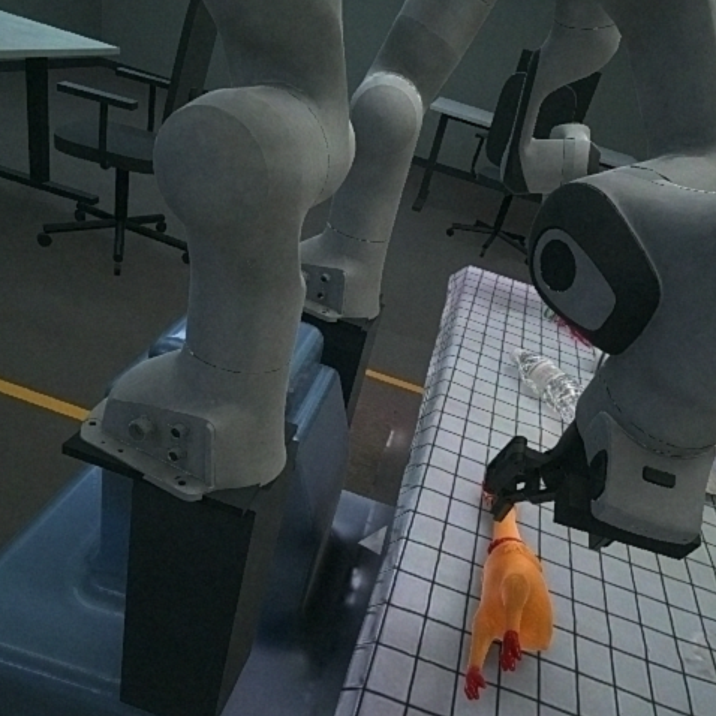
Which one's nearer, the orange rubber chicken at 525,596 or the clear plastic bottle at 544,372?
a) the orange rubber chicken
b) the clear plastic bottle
a

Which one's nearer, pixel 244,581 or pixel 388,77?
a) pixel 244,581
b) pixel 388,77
a

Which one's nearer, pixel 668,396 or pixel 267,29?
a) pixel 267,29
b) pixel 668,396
b

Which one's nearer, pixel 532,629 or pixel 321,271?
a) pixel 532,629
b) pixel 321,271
a

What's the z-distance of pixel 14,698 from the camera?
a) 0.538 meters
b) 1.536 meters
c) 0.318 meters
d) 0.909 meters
d

